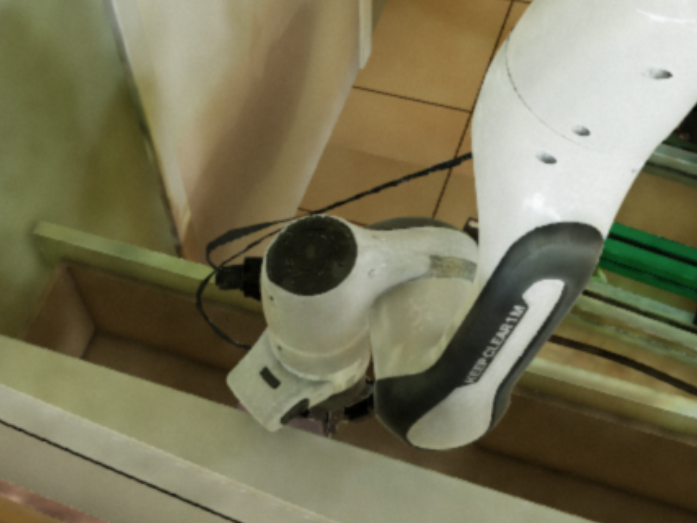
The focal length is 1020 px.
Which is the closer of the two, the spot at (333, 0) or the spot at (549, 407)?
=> spot at (549, 407)
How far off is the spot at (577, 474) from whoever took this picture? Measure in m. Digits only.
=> 1.130
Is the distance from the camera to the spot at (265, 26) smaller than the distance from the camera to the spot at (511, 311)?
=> No.
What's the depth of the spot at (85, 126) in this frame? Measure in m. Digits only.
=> 1.175
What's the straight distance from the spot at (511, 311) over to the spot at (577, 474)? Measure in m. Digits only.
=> 0.522
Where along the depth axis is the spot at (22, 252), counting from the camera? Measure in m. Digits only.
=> 1.101
